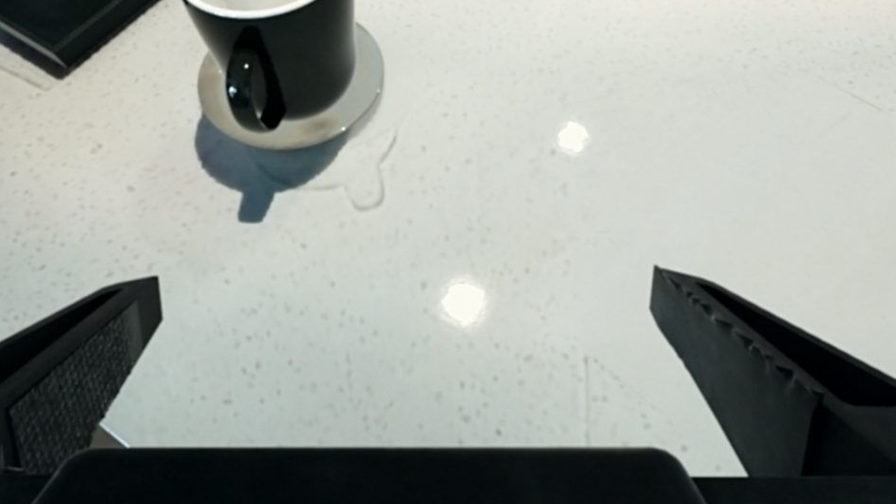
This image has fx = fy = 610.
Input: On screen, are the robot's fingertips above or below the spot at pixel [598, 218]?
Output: below
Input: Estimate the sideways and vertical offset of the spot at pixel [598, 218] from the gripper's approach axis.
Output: 10.6 cm to the right, 5.3 cm down
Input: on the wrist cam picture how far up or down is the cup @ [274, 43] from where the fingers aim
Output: 4.1 cm up
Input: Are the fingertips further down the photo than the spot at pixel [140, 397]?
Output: no
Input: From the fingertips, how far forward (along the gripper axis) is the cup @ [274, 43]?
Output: 19.0 cm
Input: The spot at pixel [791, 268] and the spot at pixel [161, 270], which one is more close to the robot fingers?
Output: the spot at pixel [161, 270]
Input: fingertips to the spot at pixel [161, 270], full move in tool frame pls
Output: 13.0 cm to the left, 7.6 cm down, 18.6 cm forward
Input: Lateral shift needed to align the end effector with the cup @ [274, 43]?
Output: 6.3 cm to the left
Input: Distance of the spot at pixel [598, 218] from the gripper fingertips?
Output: 23.6 cm
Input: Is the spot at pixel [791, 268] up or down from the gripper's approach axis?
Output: down
